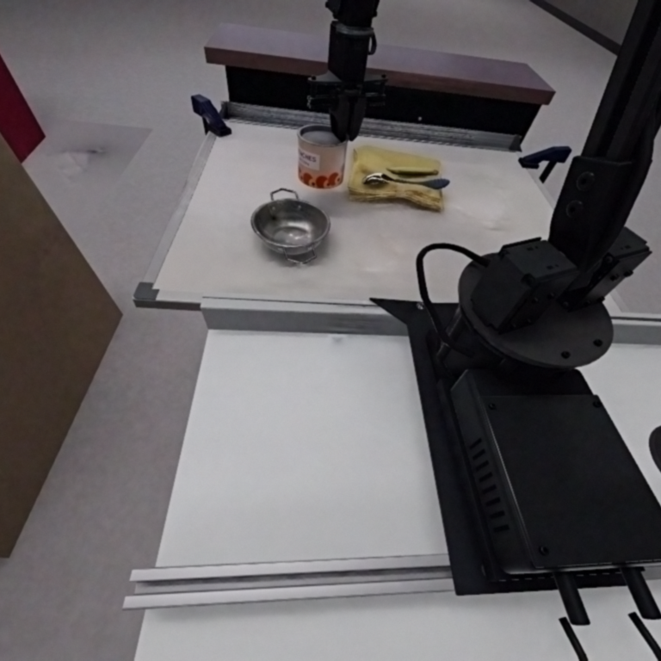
1. What's the actual width across the tin can at 320,143 (mm)?
Side to side, the width of the tin can at 320,143 is about 62 mm.
2. What distance is the tin can at 320,143 from the camera at (mm)?
The tin can at 320,143 appears at a camera distance of 425 mm.
